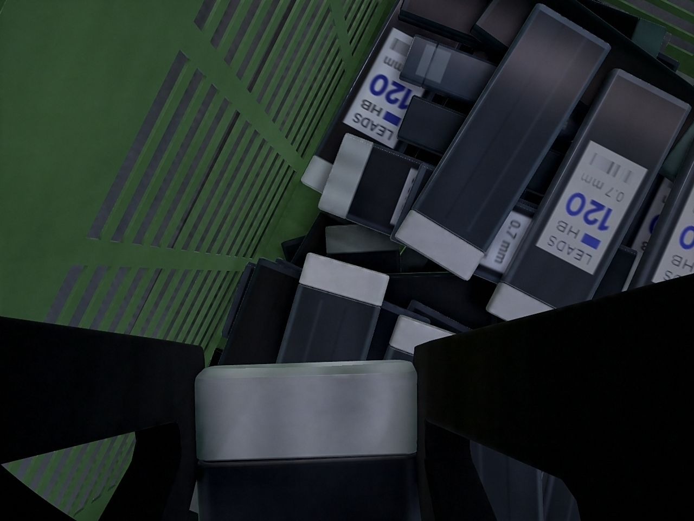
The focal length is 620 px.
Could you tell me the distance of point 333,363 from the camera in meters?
0.092

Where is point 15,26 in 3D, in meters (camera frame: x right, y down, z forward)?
(-0.051, -0.036, 0.094)

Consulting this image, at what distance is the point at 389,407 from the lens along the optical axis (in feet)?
0.284

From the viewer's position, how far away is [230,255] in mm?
248

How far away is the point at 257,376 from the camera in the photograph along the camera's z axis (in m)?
0.087

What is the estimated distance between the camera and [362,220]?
0.245m

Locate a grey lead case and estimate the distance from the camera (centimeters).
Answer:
(614, 144), 22.7 centimeters

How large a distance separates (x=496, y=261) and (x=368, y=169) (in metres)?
0.061

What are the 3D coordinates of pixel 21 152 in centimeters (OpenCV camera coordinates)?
(-5.7, -1.9, 10.9)

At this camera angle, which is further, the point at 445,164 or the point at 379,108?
the point at 379,108

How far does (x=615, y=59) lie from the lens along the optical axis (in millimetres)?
235

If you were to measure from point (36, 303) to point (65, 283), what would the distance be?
6.94 inches

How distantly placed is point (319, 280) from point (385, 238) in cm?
5.0

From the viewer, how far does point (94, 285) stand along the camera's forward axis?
0.298 metres

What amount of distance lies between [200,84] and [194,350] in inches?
3.69

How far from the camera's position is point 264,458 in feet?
0.285

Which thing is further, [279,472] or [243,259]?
[243,259]

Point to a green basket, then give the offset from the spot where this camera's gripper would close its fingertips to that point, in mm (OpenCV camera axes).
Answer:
(69, 57), offset (-43, -55, 15)

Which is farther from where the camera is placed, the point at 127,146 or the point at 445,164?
the point at 445,164
